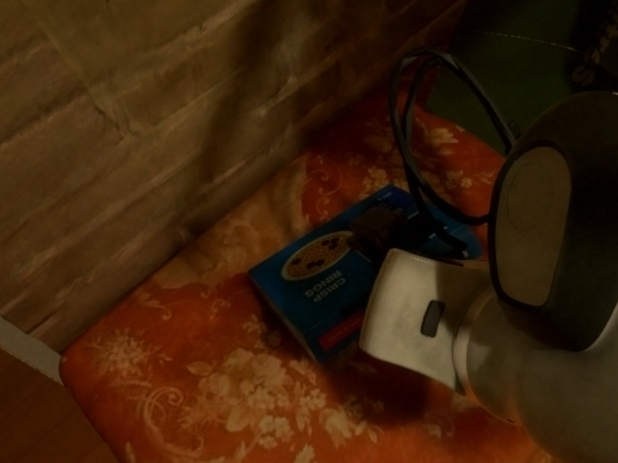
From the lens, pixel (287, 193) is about 66.6 centimeters away.
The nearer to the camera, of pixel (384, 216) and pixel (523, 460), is pixel (384, 216).
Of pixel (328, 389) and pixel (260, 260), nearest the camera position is pixel (328, 389).
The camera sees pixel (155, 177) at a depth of 55.7 centimeters.
